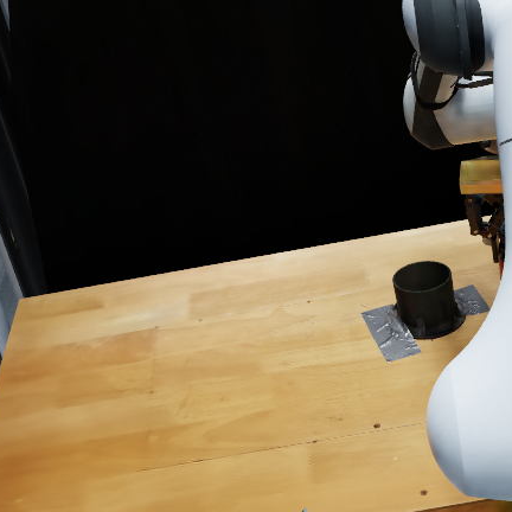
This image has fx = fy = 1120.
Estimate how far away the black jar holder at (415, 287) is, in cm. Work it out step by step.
Physical span ≈ 8.1 cm
Edge pixels: (397, 310), (453, 290)
Span in the image = √((453 - 397)² + (310 - 290)²) = 59 px
Depth = focal length × physical span / span in the image = 1120 × 8.1 / 59 = 153.8 cm
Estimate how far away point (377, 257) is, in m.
1.689
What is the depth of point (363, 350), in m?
1.501
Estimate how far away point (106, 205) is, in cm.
196.7
